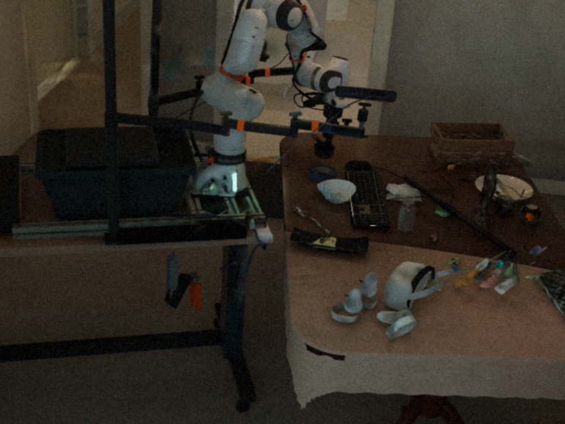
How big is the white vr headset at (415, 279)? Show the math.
Actual span ≈ 18.9 cm
Edge pixels: (384, 301), (433, 267)
Span in the image = √((433 − 384)² + (301 − 267)²) = 60 px
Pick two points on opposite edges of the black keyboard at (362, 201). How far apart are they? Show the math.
Actual span ≈ 14.4 cm
Edge pixels: (348, 203), (385, 198)
Span in the image = √((385 − 348)² + (203 − 198)²) = 37 px
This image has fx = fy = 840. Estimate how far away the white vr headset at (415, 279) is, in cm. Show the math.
Distance from the camera = focal length × actual span ÷ span in the image = 840 × 18.9 ÷ 60 = 264.6 cm
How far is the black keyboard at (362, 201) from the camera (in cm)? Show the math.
Distance from the camera = focal length × actual span ÷ span in the image = 840 × 14.4 ÷ 37 = 326.9 cm
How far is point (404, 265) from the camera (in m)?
2.576
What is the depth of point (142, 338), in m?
3.285
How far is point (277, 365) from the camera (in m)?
3.467
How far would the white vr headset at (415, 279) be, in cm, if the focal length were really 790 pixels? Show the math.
Distance from the camera = focal length × actual span ÷ span in the image = 790 × 18.9 ÷ 60 = 248.8 cm
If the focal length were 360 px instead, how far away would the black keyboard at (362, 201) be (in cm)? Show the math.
Distance from the camera = focal length × actual span ÷ span in the image = 360 × 14.4 ÷ 37 = 140.1 cm
